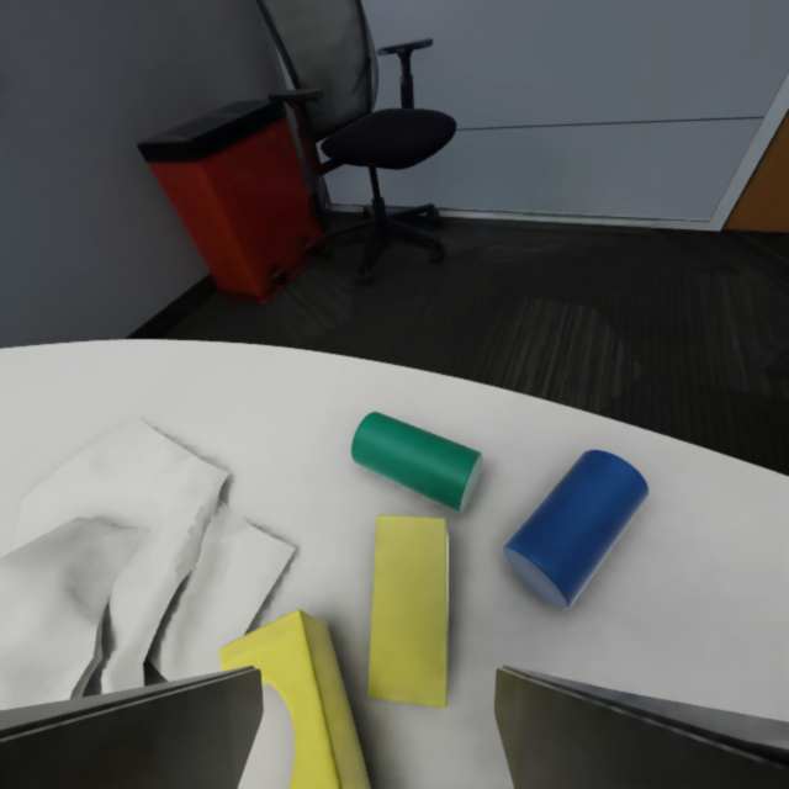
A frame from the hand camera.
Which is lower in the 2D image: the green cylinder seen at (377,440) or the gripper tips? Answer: the gripper tips
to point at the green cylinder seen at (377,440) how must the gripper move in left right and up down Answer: left: 0.5 cm, then up: 2.5 cm
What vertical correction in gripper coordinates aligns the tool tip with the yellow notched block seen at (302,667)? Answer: down: 3.2 cm
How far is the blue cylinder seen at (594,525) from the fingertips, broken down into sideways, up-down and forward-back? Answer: right: 8.0 cm, then up: 0.4 cm, then forward: 5.9 cm
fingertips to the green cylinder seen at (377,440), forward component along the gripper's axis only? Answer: roughly 10.2 cm
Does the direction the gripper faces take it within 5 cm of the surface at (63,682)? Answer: nope
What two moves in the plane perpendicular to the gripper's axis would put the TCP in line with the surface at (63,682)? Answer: left: 11.4 cm, then down: 4.6 cm
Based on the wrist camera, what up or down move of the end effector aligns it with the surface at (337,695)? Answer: down: 4.9 cm
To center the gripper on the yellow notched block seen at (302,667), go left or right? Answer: left
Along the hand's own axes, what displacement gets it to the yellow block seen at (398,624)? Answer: right: 0.5 cm, then down: 3.5 cm, then forward: 5.6 cm
